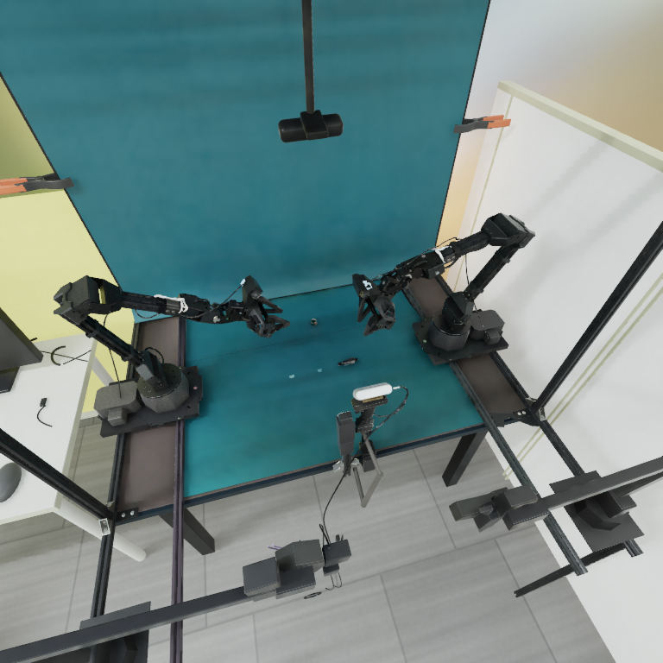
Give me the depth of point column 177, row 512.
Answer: Approximately 94.0 cm.
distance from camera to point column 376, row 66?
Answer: Approximately 102.3 cm.
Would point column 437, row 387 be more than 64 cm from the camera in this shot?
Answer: Yes.
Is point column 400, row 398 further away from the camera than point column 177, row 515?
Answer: Yes.
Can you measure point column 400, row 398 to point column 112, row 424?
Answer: Approximately 84.9 cm.
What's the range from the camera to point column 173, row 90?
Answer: Approximately 94.9 cm.
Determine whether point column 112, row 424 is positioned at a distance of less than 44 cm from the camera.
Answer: No.
